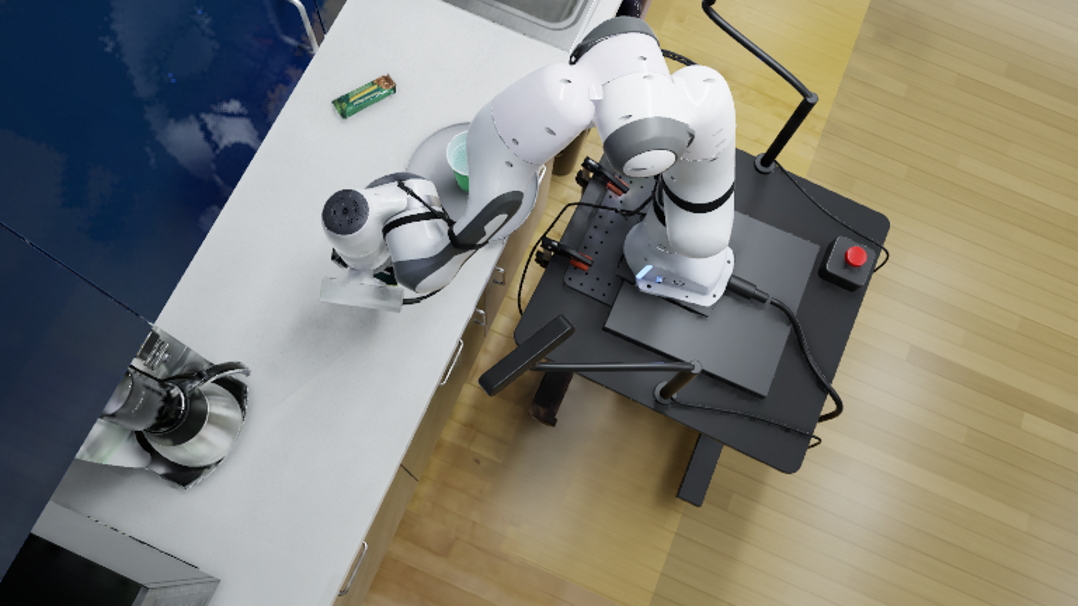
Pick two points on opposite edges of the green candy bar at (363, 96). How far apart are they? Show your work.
Actual size: about 13.3 cm
Opposite edges: (337, 110), (395, 81)
Size in the image = sqrt((395 - 337)^2 + (110 - 81)^2) = 65 px
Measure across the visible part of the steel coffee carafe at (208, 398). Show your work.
Actual size: about 20.0 cm
Opposite edges: (175, 462), (228, 362)
Size in the image = sqrt((228 - 175)^2 + (462 - 362)^2) = 113 px
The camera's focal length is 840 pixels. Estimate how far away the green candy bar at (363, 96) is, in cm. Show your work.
Depth = focal length * actual size / size in the image = 840 * 13.3 / 65 = 171.9 cm
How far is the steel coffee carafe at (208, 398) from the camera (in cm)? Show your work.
Depth = focal length * actual size / size in the image = 840 * 20.0 / 113 = 148.7 cm
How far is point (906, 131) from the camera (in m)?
2.742
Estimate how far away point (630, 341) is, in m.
1.684
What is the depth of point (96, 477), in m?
1.487
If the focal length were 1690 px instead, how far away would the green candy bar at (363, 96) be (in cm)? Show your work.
Depth = focal length * actual size / size in the image = 1690 * 13.3 / 65 = 345.8 cm
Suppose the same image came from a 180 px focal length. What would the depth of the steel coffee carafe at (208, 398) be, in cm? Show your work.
Depth = focal length * actual size / size in the image = 180 * 20.0 / 113 = 31.9 cm
